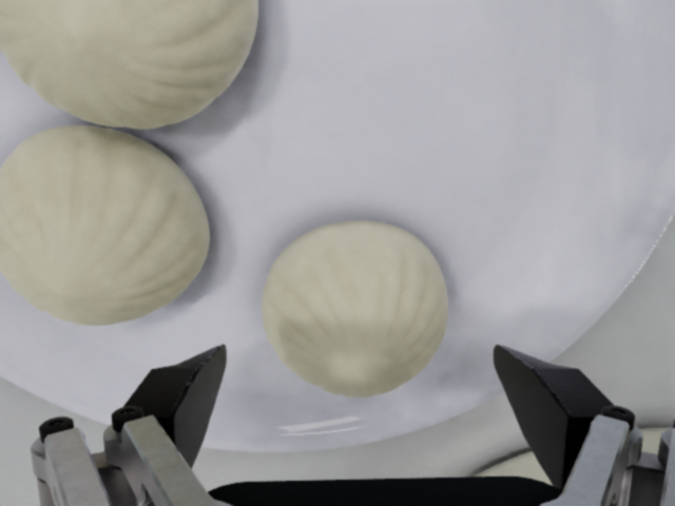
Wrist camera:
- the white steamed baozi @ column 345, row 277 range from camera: 21 centimetres
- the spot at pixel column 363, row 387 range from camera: 21 centimetres
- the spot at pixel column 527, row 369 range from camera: 15 centimetres
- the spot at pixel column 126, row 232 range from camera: 19 centimetres
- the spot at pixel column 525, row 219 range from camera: 23 centimetres
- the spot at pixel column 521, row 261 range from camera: 24 centimetres
